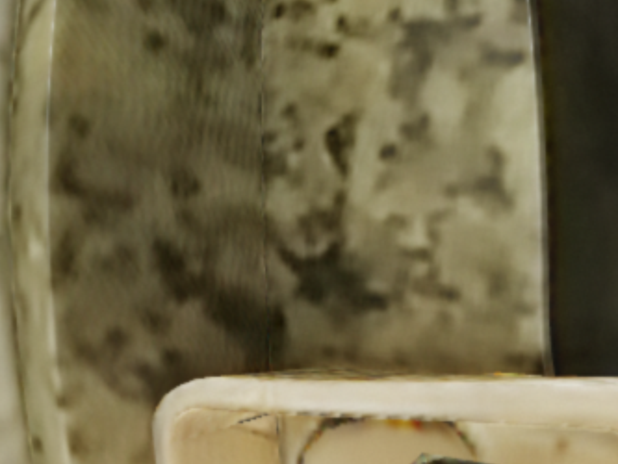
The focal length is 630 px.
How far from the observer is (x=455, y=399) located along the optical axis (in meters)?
0.12

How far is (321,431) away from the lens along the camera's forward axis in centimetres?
18.3

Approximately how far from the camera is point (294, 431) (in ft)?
0.62

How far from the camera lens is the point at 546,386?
0.11 metres

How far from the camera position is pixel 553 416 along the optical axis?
0.372 feet

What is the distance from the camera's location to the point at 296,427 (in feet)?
0.62

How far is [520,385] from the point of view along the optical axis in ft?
0.38
